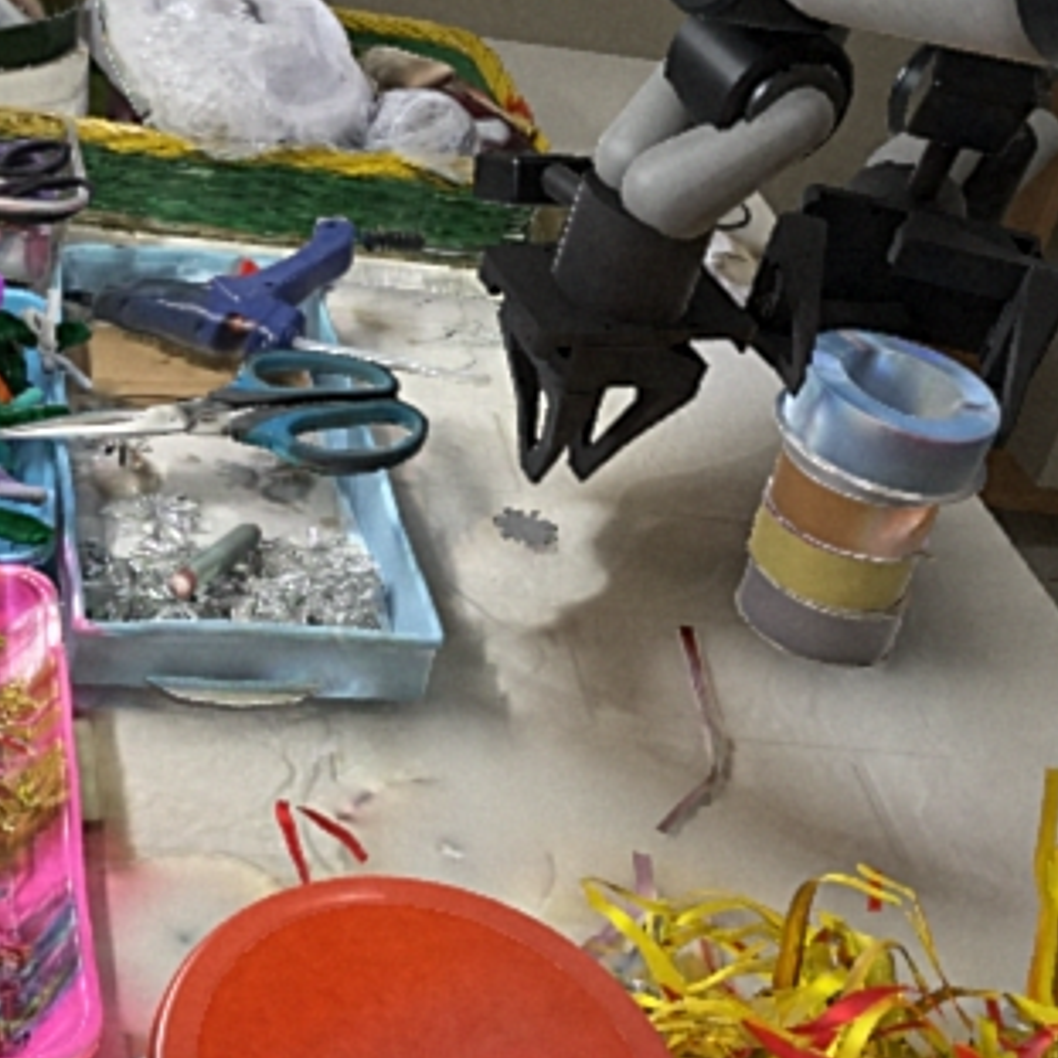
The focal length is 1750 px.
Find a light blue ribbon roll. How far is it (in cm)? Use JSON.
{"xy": [933, 430], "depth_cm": 67.7}
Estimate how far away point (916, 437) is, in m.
0.671
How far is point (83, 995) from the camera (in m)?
0.504
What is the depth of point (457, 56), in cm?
121.5
